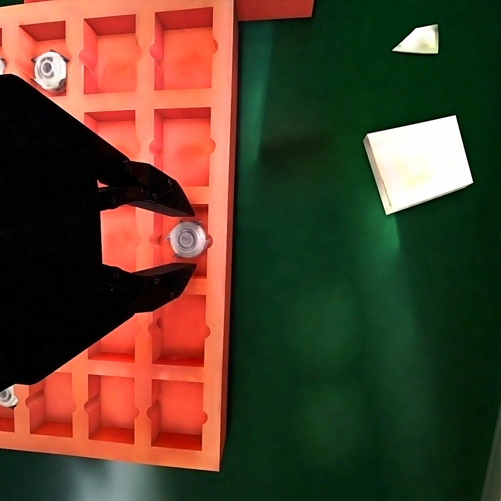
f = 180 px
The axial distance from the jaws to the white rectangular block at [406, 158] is 0.025m.
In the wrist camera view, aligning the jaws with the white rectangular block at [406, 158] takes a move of 0.236m right and 0.087m up.
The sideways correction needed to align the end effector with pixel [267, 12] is 0.088m right.
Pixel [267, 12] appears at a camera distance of 0.202m.
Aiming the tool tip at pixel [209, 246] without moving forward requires 0.023m right and 0.008m down.
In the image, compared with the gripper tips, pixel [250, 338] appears lower.
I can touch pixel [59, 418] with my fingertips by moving 0.184m left, 0.237m down and 0.010m forward.
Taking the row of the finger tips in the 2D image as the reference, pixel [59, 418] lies below it.
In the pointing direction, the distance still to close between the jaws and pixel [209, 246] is 0.012m.
